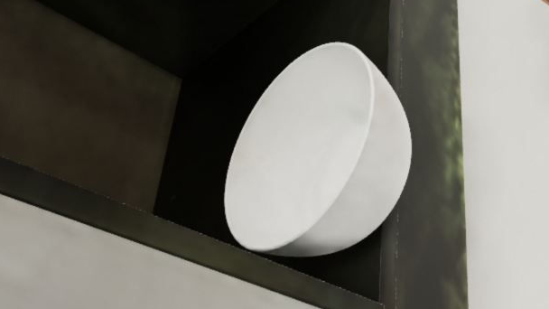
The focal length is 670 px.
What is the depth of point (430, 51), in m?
0.455
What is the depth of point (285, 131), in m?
0.399
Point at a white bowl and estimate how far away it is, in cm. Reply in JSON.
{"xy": [357, 140], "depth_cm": 38.5}
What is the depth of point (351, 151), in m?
0.385
